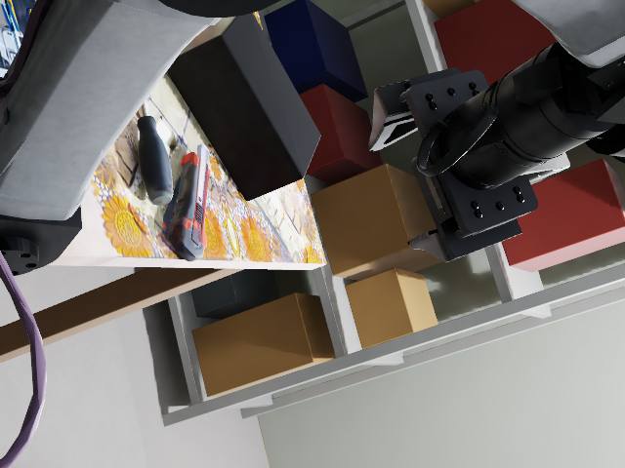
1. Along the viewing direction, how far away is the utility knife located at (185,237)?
approximately 3.2 ft
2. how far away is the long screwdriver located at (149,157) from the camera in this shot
approximately 3.2 ft
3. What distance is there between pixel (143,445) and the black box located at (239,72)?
approximately 4.8 ft
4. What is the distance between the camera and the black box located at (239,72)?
approximately 3.6 ft
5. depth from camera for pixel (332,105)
approximately 8.0 ft
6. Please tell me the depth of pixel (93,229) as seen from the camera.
approximately 2.9 ft
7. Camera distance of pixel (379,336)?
approximately 7.7 ft
